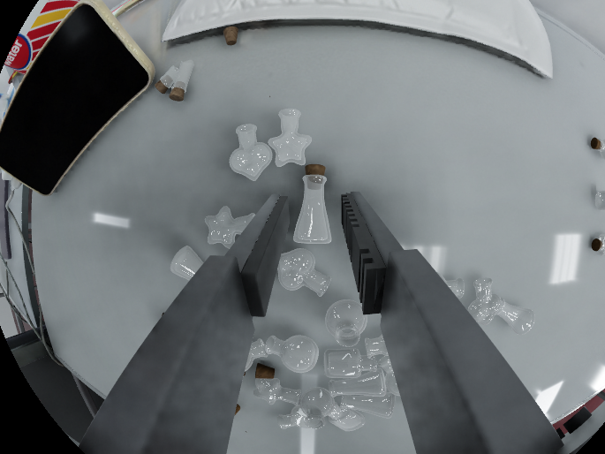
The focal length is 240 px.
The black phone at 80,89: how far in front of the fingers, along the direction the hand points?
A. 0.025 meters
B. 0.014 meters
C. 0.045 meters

B.

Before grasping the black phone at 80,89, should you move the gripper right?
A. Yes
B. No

B.

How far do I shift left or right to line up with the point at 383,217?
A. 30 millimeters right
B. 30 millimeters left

A.

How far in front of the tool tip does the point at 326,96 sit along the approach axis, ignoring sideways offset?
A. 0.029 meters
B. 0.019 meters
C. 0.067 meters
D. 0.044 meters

A.

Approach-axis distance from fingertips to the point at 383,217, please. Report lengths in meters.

0.008 meters

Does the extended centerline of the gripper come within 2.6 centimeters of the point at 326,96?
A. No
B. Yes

A.

